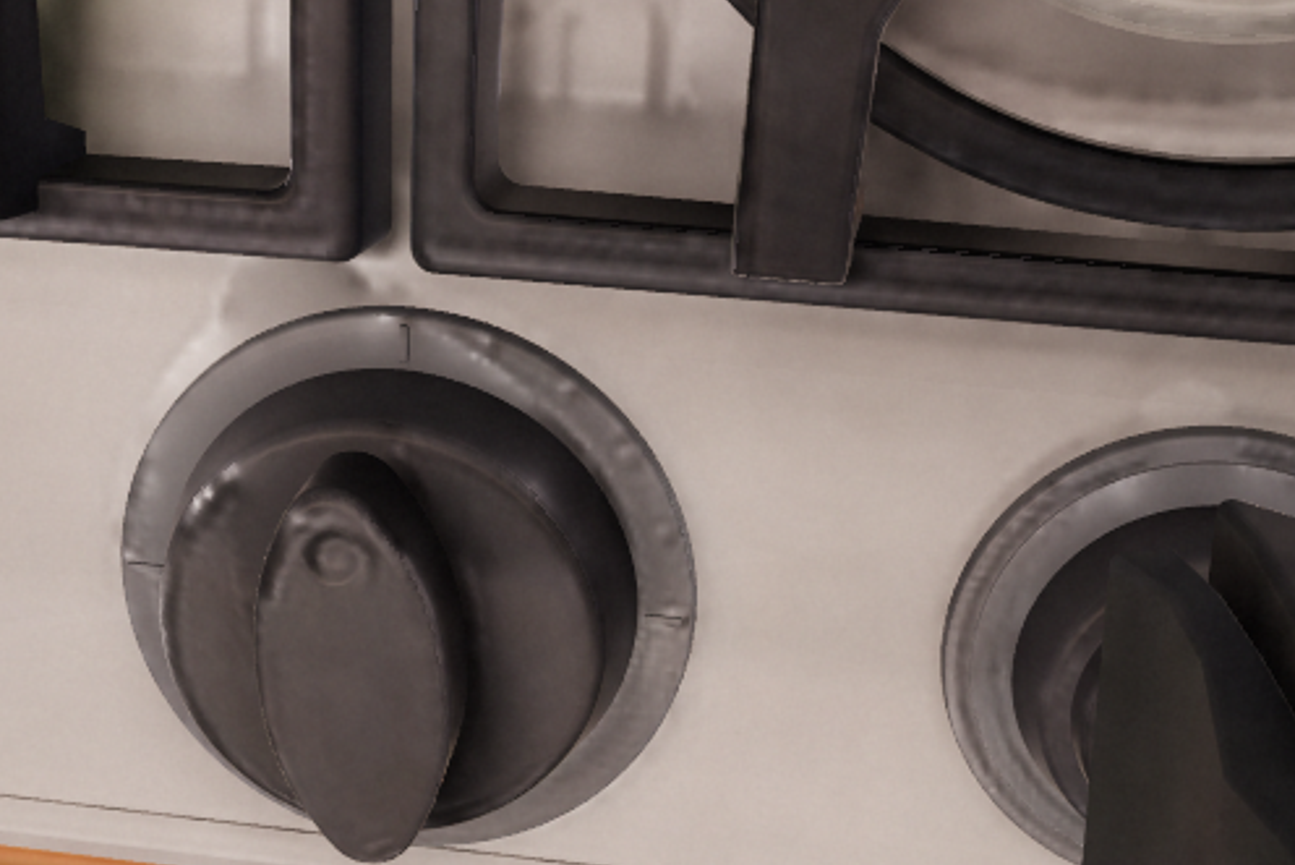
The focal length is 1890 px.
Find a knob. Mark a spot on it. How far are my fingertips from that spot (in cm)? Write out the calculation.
Where the fingertips would meet: pixel (476, 765), depth ≈ 8.5 cm
Knob: pixel (358, 578), depth ≈ 16.8 cm
Ahead = object depth - fingertip depth = 16.8 - 8.5 = 8.3 cm
Right of the fingertips ≈ -1.5 cm
Down from the fingertips ≈ 0.4 cm
Total distance = √(ahead² + right² + down²) = √(8.3² + (-1.5)² + 0.4²) = 8.4 cm
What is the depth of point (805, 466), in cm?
18.3
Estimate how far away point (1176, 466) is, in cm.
17.5
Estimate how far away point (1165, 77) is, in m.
0.167
